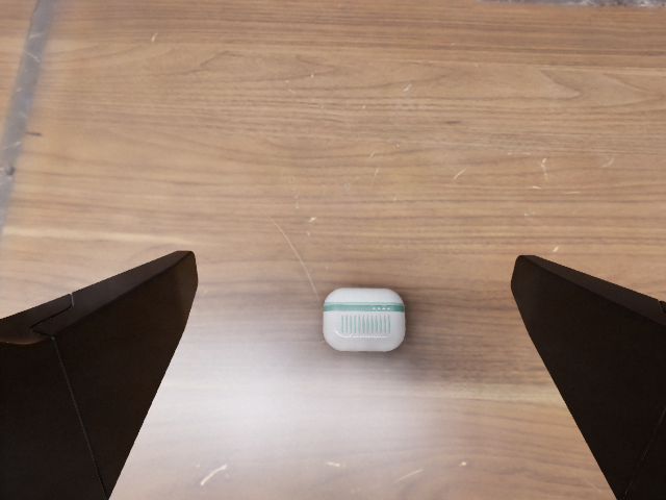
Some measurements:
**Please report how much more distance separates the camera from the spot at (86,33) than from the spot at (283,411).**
6.4 centimetres

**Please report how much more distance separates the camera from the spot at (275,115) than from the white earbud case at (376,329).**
5.8 centimetres

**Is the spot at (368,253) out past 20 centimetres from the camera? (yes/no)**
yes

